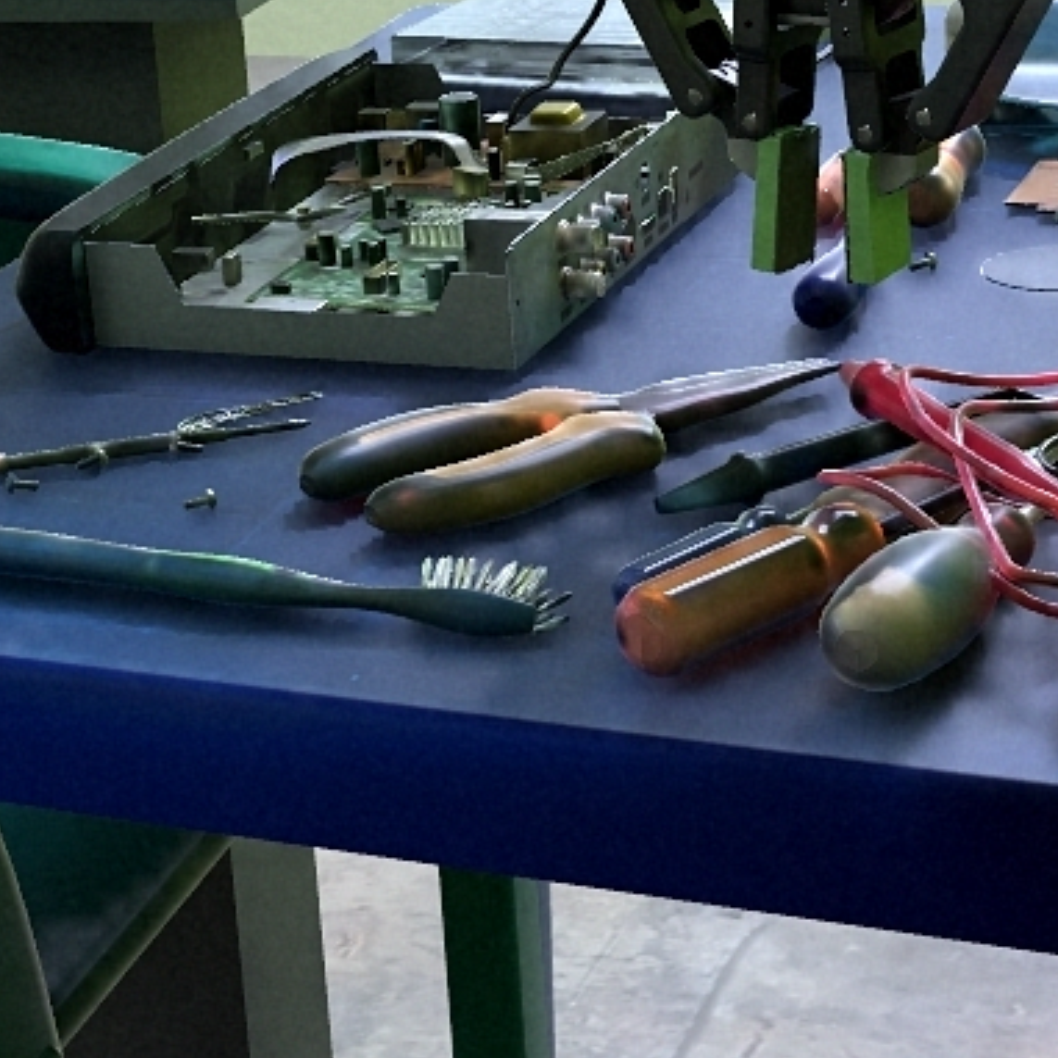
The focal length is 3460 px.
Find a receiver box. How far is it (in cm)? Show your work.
Location: (376, 168)
Opposite edges: (83, 196), (688, 217)
Span in pixels = √((688 − 83)² + (217 − 196)²) = 605 px
True span ≈ 21.1 cm
Depth = focal length × true span / span in pixels = 3460 × 21.1 / 605 = 120.7 cm
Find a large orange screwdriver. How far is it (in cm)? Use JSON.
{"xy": [676, 620], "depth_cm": 83.1}
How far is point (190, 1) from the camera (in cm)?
158.6
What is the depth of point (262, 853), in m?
1.798
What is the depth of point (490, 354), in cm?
107.1
